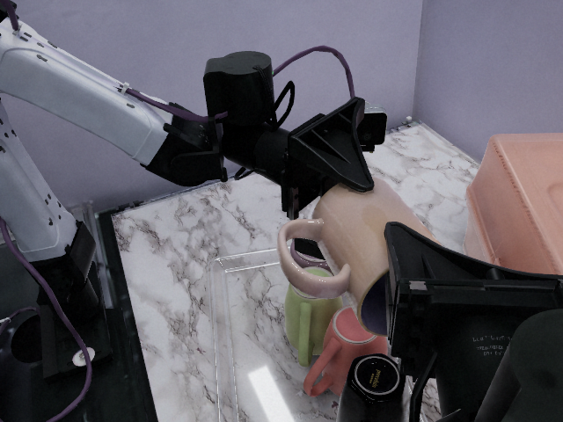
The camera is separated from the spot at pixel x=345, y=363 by 556 mm.
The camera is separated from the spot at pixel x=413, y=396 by 260 mm.
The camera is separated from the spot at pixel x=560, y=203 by 541 mm.
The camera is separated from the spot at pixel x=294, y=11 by 901 mm.
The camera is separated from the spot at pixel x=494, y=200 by 623 mm.
